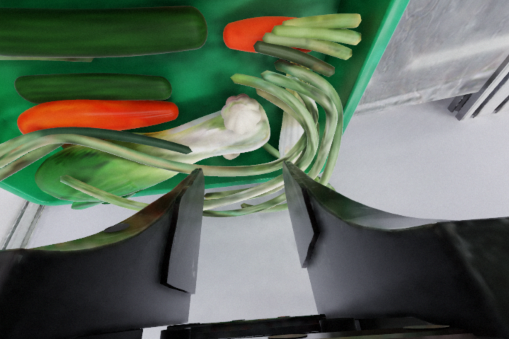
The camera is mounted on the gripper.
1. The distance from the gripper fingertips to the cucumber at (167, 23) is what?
10.9 cm
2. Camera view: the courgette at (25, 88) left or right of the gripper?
Left
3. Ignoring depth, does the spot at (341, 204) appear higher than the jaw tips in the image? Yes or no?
No
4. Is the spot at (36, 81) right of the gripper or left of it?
Left
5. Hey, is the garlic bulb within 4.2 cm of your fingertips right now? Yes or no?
No
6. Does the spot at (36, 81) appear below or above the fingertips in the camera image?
Above
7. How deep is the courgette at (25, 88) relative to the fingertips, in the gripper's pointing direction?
8.9 cm
